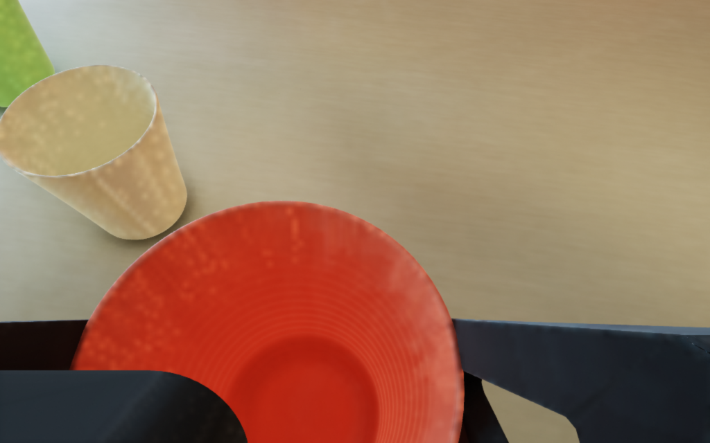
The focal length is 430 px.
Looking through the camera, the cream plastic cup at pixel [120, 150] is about 11.1 inches away.
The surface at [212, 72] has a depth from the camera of 14.2 inches.
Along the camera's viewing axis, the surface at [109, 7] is 16.0 inches out.
